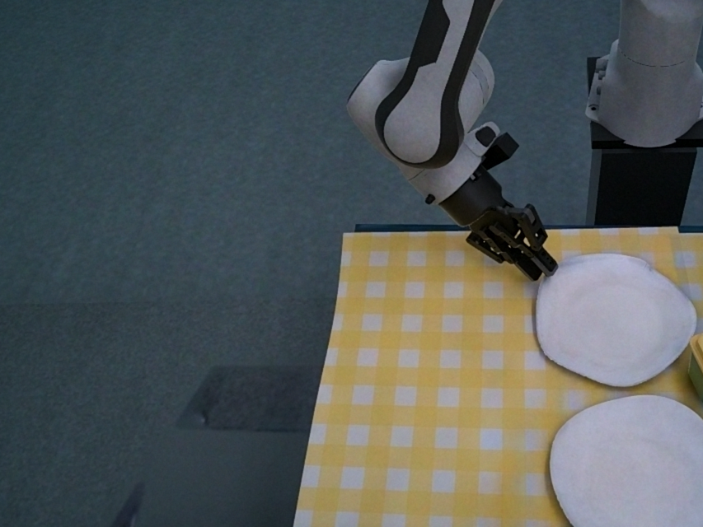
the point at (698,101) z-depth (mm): 1201
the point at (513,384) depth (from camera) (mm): 1019
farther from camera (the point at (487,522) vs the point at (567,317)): point at (567,317)
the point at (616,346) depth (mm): 1027
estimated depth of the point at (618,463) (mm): 933
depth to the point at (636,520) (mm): 890
